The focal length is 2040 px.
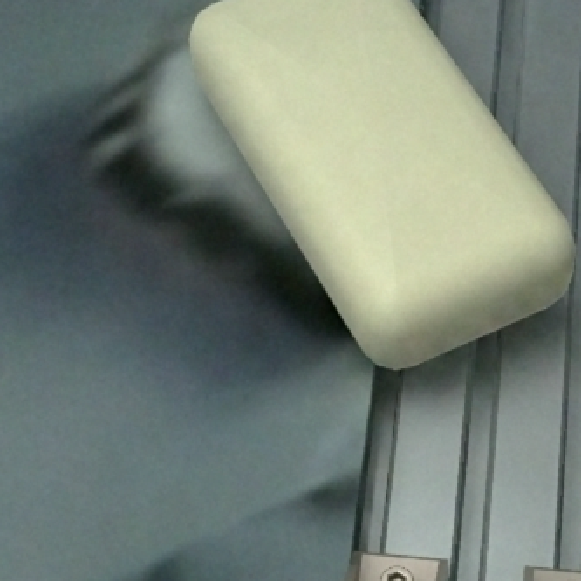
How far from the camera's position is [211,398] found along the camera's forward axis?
0.615 metres

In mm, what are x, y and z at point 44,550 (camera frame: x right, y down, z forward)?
(-70, 75, 588)

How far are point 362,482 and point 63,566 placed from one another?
9.6 centimetres

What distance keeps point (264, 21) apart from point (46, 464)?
159 millimetres

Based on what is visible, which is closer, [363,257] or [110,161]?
[363,257]

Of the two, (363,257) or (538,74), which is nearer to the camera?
(363,257)

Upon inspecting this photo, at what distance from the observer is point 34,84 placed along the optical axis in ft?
2.266

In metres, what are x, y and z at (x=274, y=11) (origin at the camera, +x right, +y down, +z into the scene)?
(-0.005, -0.089, 0.656)

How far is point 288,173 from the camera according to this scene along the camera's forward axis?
622mm

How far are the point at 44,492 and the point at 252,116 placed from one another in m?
0.134

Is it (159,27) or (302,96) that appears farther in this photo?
(159,27)

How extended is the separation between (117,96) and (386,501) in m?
0.170

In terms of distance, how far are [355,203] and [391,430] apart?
7.4 centimetres

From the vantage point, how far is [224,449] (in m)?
0.604

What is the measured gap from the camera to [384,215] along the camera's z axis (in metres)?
0.606

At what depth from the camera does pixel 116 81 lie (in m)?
0.690

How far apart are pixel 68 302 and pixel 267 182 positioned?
0.237 feet

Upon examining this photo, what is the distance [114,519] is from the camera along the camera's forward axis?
1.943 feet

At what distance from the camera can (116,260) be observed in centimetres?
64.6

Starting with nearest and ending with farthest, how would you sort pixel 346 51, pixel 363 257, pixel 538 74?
pixel 363 257 → pixel 346 51 → pixel 538 74

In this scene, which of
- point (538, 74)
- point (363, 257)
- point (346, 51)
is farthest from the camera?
point (538, 74)

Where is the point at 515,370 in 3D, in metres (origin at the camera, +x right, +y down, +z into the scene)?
(0.070, 0.025, 0.632)

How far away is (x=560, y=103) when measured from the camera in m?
0.694
